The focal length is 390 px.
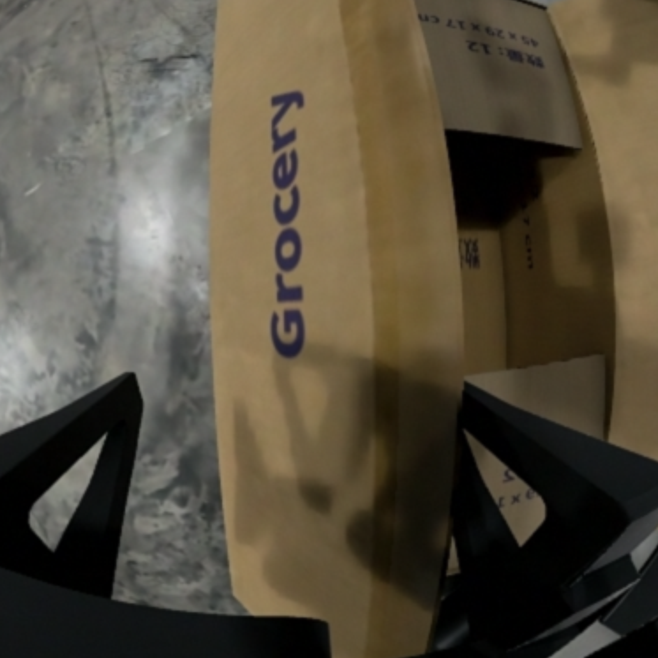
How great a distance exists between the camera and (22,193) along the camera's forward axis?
32.8 centimetres

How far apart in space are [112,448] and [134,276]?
1.009ft

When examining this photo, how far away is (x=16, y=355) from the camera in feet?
1.11

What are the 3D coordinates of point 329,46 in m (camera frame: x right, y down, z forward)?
(0.003, -0.103, 0.118)

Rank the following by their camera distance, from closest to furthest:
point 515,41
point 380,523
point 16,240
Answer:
1. point 380,523
2. point 515,41
3. point 16,240

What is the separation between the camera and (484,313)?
404 millimetres

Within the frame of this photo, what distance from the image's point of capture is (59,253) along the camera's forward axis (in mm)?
341

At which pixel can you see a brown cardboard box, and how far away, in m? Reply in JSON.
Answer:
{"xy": [480, 258], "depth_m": 0.401}

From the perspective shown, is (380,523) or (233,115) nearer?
(380,523)

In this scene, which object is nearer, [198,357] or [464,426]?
[464,426]

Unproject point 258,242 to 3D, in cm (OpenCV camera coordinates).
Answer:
(-3.0, -3.7, 16.2)

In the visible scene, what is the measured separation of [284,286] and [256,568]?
152 mm

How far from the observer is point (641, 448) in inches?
9.02

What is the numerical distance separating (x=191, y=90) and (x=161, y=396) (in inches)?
13.02

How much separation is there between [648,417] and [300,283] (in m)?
0.28

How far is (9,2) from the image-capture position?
294 mm

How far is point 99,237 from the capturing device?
13.68 inches

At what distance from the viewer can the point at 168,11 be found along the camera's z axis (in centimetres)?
34.0
